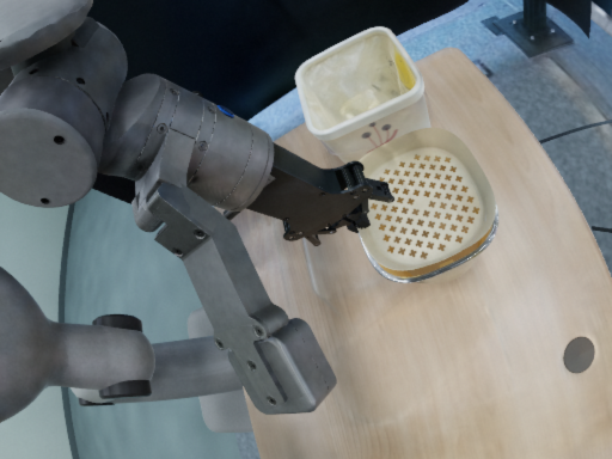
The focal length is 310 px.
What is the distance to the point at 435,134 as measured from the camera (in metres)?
0.286

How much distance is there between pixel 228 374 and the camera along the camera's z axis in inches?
28.90

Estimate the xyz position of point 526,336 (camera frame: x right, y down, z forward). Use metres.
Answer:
(0.276, 0.134, 0.296)

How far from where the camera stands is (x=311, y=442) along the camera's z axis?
392 mm

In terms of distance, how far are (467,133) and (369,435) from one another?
46.9cm

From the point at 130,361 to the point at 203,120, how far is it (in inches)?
18.44

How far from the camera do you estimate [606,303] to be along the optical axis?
246 millimetres

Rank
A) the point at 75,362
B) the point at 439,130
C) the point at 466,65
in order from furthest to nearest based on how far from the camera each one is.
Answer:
the point at 466,65 > the point at 75,362 > the point at 439,130

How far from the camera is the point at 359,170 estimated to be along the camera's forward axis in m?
0.230

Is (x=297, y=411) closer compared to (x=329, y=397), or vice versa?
(x=297, y=411)

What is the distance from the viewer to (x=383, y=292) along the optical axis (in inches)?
16.27

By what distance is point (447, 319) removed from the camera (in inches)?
14.06

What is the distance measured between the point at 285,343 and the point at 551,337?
36.1cm

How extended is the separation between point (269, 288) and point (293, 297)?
0.051 meters

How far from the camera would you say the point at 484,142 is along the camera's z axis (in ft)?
1.282

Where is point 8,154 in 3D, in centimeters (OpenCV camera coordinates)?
(-11.2, -2.8, 7.4)

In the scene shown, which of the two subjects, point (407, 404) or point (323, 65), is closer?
point (407, 404)
